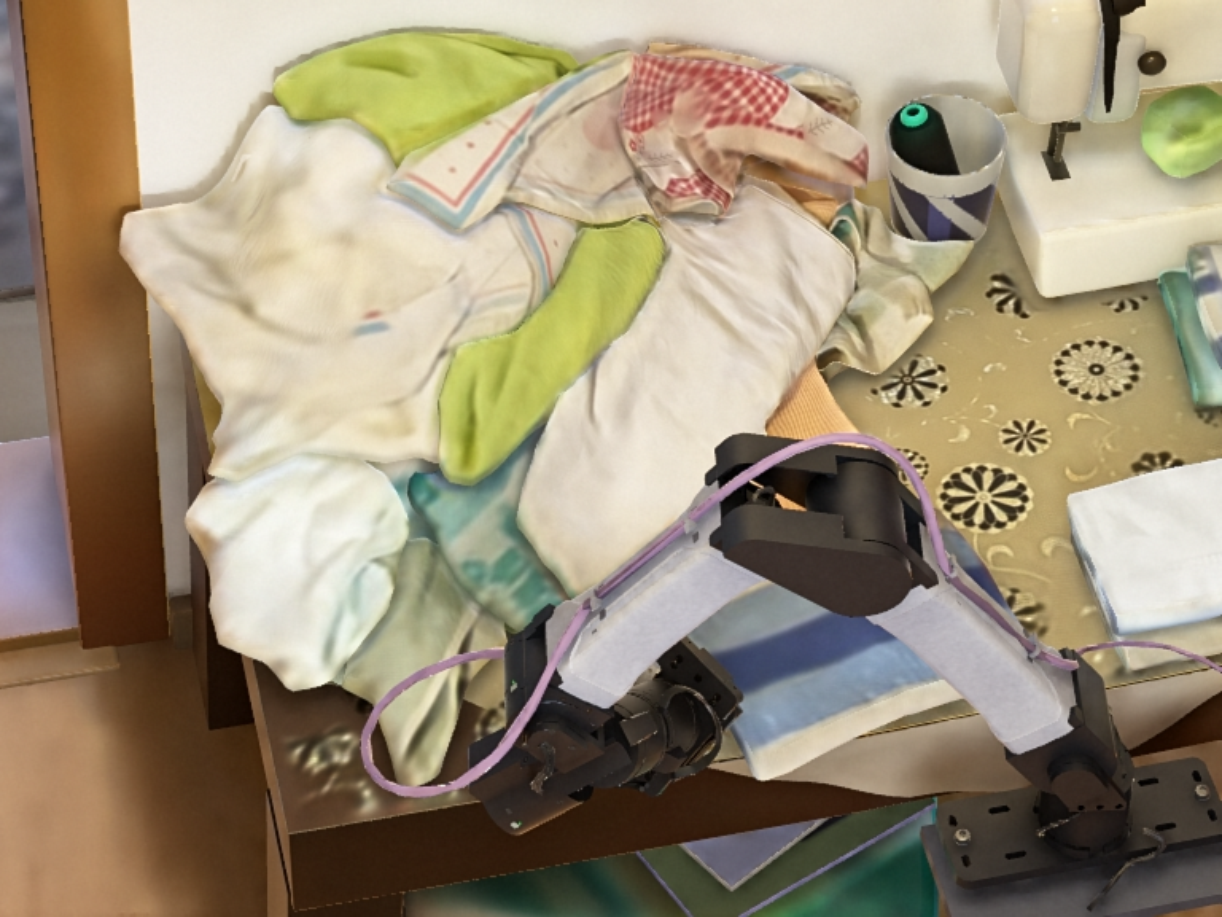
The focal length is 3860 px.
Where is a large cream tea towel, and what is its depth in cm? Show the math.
Position in the image: (333, 260)
Endpoints: (247, 479), (388, 153)
Size in the image = √((388 - 247)² + (479 - 153)²) = 355 px
Actual size ≈ 26.5 cm
Depth = focal length · actual size / size in the image = 3860 · 26.5 / 355 = 288.1 cm
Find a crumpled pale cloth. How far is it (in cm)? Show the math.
Position in the image: (341, 529)
Endpoints: (210, 597), (405, 542)
Size in the image = √((405 - 210)² + (597 - 542)²) = 203 px
Actual size ≈ 14.9 cm
Depth = focal length · actual size / size in the image = 3860 · 14.9 / 203 = 283.3 cm
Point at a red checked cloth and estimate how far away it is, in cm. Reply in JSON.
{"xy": [712, 113], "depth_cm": 304.0}
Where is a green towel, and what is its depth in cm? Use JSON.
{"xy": [573, 328], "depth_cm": 284.1}
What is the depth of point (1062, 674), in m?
2.598
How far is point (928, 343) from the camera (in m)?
3.068
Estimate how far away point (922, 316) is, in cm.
305.2
